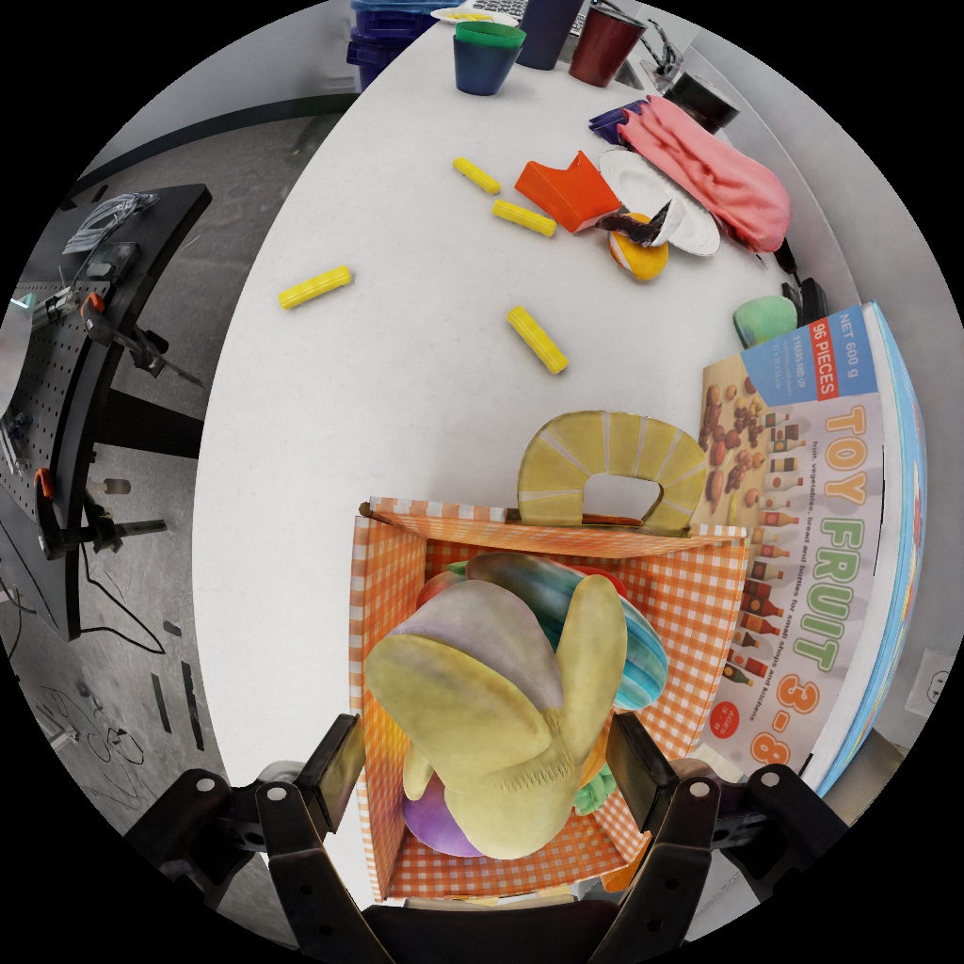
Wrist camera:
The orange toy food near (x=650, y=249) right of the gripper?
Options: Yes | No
Yes
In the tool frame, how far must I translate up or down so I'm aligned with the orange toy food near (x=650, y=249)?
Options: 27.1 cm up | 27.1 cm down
27.1 cm up
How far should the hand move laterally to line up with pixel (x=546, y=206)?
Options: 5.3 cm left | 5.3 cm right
5.3 cm right
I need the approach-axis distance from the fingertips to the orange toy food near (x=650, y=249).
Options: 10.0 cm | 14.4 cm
10.0 cm
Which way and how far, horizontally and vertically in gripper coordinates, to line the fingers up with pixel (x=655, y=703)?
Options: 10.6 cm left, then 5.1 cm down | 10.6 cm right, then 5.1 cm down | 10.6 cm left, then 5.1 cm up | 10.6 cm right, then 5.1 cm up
10.6 cm right, then 5.1 cm down
